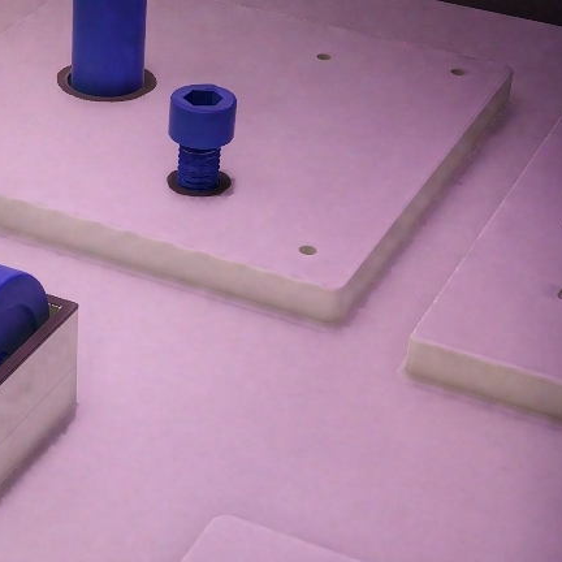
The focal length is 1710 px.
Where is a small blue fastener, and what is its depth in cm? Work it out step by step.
Location: (194, 121)
Opposite edges: (197, 191), (204, 83)
Span in pixels = √((204 - 197)² + (191 - 83)²) = 108 px
True span ≈ 2.1 cm
Depth = focal length × true span / span in pixels = 1710 × 2.1 / 108 = 33.2 cm
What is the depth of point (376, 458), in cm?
28.0
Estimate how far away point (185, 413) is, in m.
0.290
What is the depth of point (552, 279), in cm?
31.2
